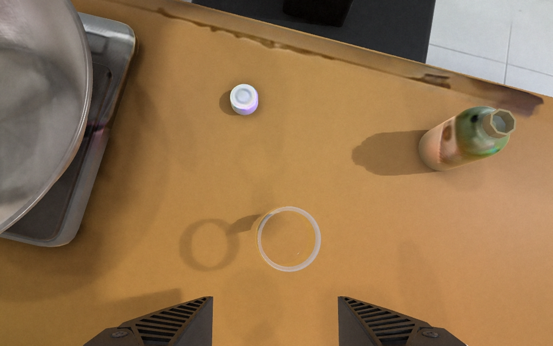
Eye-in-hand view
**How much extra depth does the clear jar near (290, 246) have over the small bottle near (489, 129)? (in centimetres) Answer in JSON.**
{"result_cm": 4.8}

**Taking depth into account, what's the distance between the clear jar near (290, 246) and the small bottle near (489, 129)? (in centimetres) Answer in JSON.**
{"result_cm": 16.0}

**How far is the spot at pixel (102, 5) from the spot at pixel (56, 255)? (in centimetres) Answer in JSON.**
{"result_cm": 21.4}

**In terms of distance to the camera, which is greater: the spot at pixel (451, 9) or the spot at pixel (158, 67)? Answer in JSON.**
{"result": "spot at pixel (451, 9)"}

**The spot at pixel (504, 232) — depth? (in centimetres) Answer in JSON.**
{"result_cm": 26.8}

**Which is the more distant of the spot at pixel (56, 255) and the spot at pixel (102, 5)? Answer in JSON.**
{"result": "spot at pixel (102, 5)"}

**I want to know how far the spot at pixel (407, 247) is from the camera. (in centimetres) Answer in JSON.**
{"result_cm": 26.1}

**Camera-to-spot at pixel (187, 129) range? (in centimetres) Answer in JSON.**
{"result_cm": 26.7}

